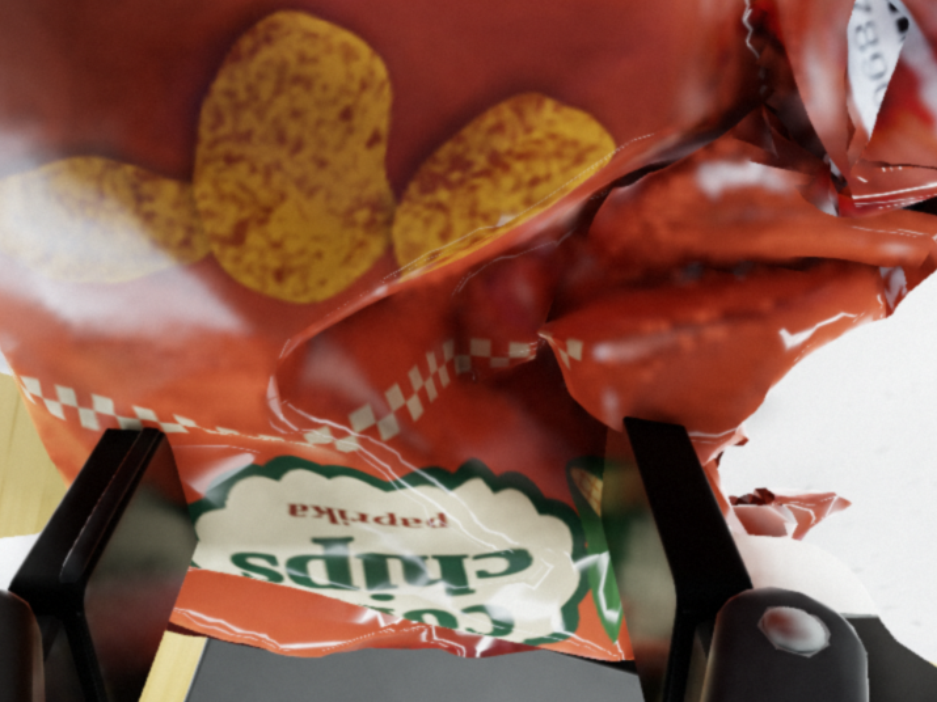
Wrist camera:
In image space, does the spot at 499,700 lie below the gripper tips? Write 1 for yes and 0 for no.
1
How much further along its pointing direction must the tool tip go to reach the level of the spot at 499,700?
8.4 cm
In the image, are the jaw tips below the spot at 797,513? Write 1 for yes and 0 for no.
0
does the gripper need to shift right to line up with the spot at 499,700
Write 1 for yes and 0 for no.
1
